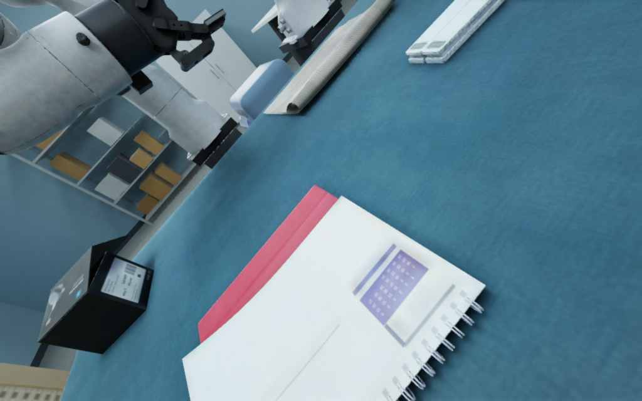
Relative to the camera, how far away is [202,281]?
1.175 ft

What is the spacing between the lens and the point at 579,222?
0.464 feet

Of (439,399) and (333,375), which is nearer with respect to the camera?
(439,399)

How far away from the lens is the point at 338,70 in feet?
1.646

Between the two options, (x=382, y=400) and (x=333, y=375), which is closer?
(x=382, y=400)

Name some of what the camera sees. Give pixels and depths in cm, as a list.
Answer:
- white folded stand (442, 36): 30.5 cm
- grey placemat (357, 31): 48.7 cm
- black box (97, 304): 38.1 cm

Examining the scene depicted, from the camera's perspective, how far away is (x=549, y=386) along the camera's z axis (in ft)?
0.377

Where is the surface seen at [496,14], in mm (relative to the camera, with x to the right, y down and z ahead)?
(202, -214, 295)

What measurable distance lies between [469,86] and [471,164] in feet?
0.335

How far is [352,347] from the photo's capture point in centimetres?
16.6

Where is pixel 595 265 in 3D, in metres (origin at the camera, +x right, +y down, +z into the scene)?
(0.137, 0.032, 0.128)

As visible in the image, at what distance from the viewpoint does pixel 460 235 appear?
0.582 ft

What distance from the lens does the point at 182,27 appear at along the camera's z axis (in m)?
0.352

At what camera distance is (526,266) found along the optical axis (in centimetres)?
14.5

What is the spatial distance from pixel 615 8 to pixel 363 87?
0.841ft

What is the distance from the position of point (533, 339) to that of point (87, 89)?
465 mm

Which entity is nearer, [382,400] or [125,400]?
[382,400]

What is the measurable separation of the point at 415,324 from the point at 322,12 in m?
0.903
